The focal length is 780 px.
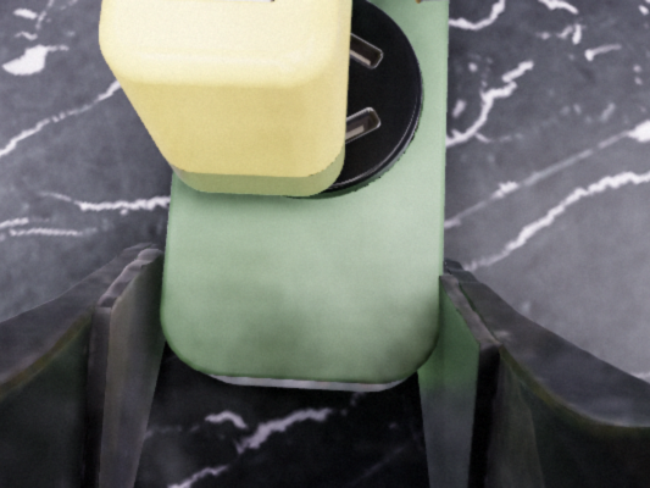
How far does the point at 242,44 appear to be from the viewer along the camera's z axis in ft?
0.262

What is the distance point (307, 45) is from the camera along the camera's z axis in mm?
80

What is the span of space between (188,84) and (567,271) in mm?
97

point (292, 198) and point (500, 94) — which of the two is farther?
point (500, 94)

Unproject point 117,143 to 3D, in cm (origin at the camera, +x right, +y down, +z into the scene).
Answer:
(-4.3, -2.1, 15.9)

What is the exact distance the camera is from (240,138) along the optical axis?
9.6 centimetres

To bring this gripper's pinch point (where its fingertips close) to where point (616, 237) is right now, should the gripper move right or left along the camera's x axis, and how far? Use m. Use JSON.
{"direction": "right", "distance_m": 0.061}

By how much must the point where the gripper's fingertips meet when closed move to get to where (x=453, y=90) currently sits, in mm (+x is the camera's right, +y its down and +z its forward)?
(30, -32, 20)

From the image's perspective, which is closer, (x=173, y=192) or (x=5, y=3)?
(x=173, y=192)

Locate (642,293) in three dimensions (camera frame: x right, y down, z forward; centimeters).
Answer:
(6.2, 1.0, 15.2)

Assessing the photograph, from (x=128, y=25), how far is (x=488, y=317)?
0.059 m

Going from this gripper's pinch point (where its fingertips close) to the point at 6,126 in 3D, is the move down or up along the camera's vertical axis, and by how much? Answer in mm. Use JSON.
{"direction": "up", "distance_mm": 25}

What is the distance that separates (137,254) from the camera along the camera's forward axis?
133mm

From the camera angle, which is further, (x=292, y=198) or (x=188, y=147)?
(x=292, y=198)

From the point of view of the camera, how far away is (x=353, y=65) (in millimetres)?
129

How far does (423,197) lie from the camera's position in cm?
12.7

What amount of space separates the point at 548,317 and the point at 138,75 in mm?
99

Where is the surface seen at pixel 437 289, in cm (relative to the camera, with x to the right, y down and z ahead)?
(1.8, 0.7, 12.4)

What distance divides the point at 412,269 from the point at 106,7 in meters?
0.064

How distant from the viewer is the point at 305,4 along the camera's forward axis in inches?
3.18

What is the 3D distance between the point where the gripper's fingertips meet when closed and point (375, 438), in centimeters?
3.9

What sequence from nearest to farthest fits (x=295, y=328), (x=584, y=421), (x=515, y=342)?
(x=584, y=421) < (x=515, y=342) < (x=295, y=328)

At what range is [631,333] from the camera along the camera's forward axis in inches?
5.93

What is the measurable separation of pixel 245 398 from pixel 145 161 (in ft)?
0.170

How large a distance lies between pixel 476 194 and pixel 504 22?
1.49 inches

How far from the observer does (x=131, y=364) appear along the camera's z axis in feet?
0.392

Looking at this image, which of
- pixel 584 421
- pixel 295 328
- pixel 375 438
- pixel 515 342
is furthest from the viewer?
pixel 375 438
